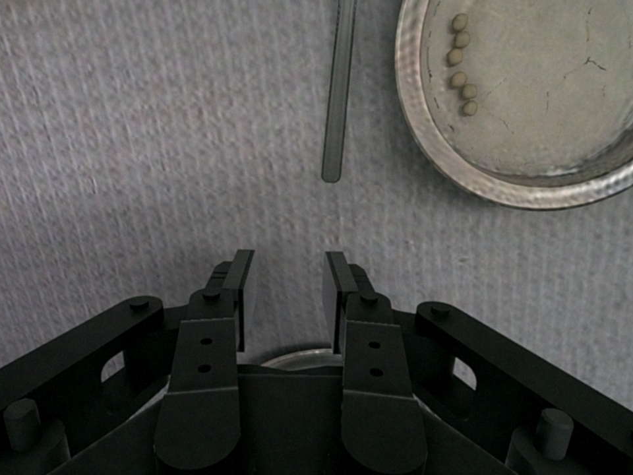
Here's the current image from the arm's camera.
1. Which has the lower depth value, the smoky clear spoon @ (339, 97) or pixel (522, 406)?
pixel (522, 406)
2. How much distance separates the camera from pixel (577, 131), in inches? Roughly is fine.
7
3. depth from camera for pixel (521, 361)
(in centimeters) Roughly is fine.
9
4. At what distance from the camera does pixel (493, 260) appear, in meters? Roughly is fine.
0.23
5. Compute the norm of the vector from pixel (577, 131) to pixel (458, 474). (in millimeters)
178
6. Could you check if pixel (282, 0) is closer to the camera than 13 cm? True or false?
False.
